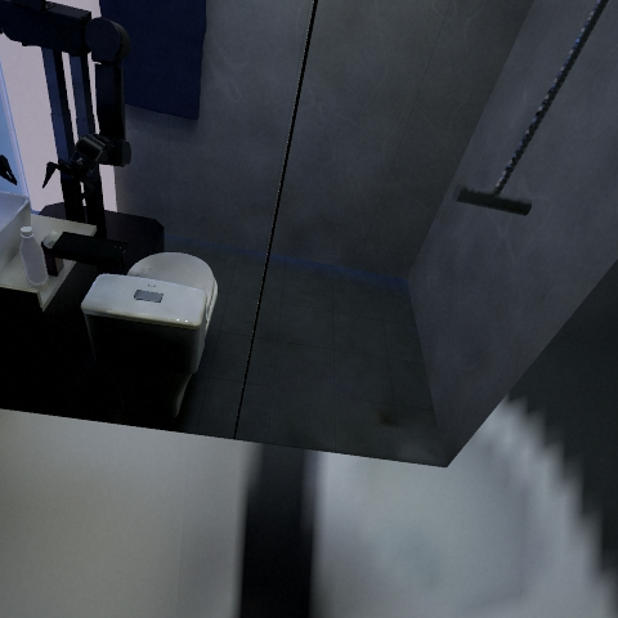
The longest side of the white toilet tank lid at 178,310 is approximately 1.2 ft.
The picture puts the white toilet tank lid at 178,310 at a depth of 5.0 ft.
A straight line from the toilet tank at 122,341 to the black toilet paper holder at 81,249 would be 1.2 ft long.
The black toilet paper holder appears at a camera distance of 4.3 ft.
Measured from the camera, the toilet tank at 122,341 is 5.2 ft away.
